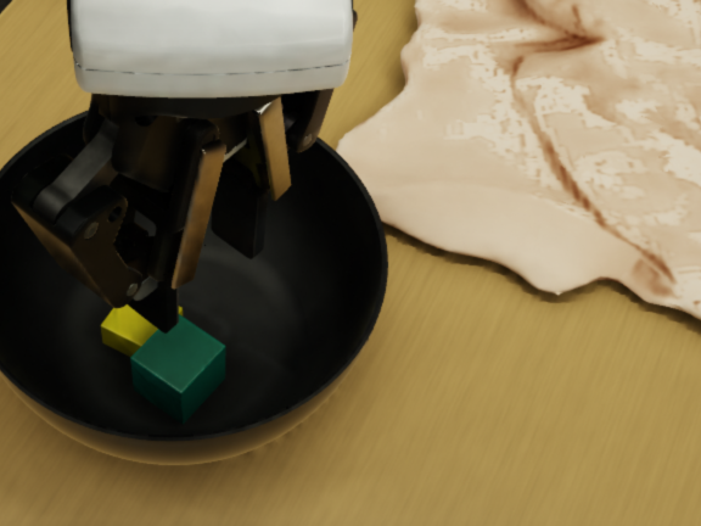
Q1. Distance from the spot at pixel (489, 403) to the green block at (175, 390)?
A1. around 14.0 cm

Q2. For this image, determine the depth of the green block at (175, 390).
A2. around 52.4 cm

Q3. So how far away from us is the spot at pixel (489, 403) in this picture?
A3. around 57.0 cm

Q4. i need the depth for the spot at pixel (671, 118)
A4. around 64.3 cm

